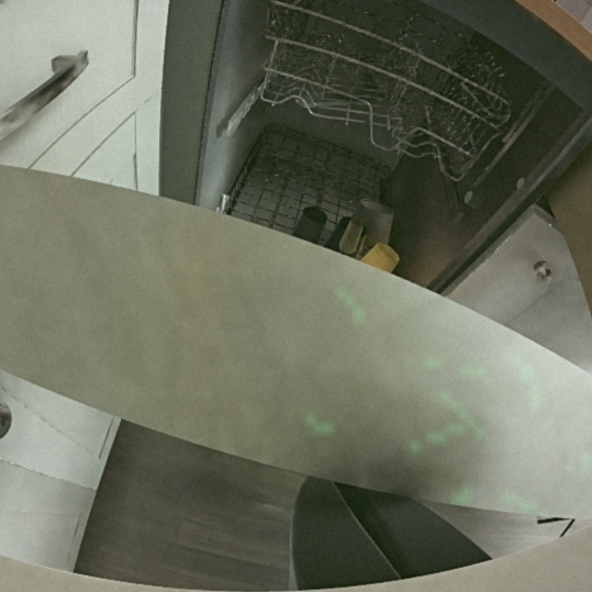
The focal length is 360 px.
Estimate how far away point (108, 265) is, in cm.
8.0
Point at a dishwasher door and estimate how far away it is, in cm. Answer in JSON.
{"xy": [478, 394], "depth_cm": 9.0}
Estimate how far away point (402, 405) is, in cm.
8.9
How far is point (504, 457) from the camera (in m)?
0.094
